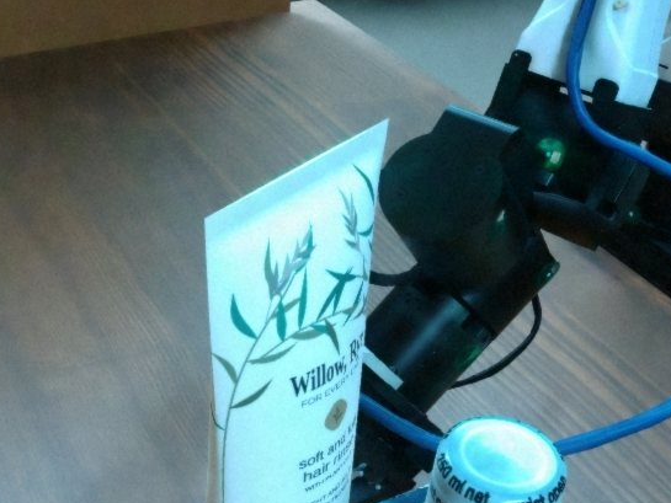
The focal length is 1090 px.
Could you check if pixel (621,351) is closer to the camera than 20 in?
no
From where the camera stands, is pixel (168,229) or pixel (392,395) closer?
pixel (392,395)
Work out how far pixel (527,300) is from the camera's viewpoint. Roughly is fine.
22 in
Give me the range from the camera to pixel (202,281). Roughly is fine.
31 in
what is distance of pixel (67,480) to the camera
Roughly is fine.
24 in
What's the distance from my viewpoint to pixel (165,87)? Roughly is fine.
41 in
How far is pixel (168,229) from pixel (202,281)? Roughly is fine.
3 in
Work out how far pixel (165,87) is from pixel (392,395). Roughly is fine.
24 in
